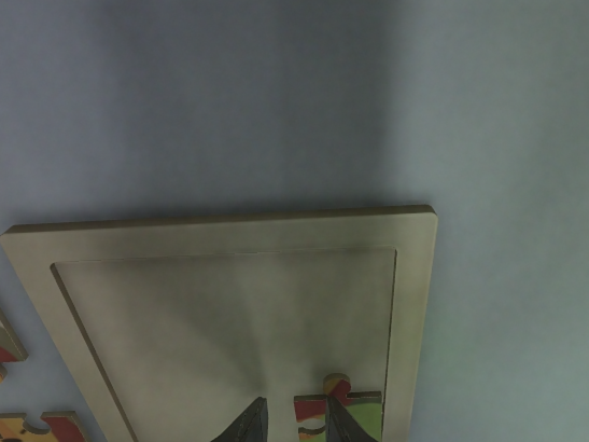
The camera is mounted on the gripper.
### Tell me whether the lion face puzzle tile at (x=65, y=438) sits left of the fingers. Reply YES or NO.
YES

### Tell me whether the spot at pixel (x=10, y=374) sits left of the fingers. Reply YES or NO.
YES

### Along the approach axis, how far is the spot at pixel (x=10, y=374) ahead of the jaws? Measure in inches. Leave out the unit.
0.4

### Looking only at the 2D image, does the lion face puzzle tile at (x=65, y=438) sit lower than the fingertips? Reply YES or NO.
YES

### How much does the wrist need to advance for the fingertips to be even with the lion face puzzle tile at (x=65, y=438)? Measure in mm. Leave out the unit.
6

